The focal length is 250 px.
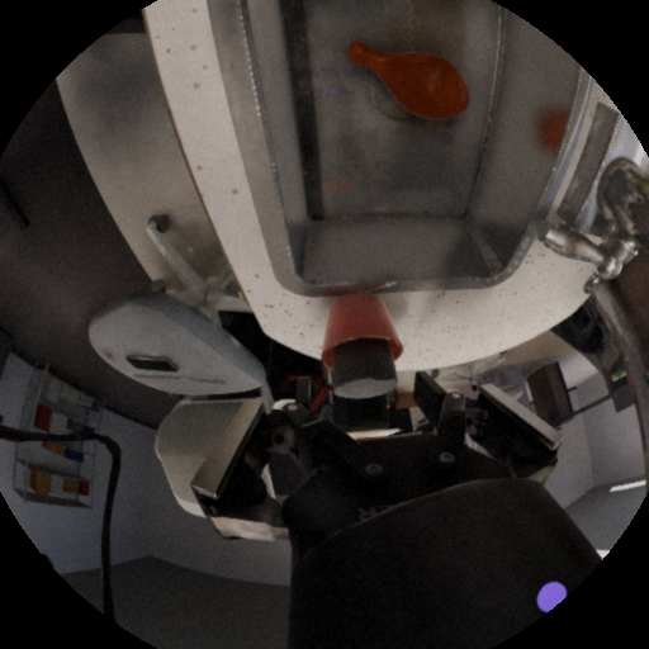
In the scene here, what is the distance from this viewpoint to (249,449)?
0.091 m

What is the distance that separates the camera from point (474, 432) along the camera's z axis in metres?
0.112

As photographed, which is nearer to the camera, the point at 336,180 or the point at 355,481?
the point at 355,481

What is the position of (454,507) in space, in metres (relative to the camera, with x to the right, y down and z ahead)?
(0.022, 0.032, 0.031)

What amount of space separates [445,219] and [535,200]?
0.093 meters

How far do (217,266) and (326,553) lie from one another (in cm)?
96.9

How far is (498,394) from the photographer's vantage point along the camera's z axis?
10.3 centimetres

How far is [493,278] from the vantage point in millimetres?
164

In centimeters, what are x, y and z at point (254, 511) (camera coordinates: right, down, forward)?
(-2.2, 5.8, 6.1)

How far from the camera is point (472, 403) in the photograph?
11.4 cm

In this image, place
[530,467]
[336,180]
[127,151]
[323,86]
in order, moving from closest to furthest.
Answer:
[530,467], [323,86], [336,180], [127,151]

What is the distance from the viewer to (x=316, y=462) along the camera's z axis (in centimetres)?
9.3

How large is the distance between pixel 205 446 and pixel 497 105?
3.143ft

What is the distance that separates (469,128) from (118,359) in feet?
2.714

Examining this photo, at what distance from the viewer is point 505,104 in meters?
0.091

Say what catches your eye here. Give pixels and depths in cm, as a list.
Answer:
- orange drumstick toy (415, 80): 8.6 cm
- tap lever (558, 240): 9.3 cm

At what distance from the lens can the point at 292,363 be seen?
2.815 ft

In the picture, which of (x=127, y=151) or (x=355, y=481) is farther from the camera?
(x=127, y=151)
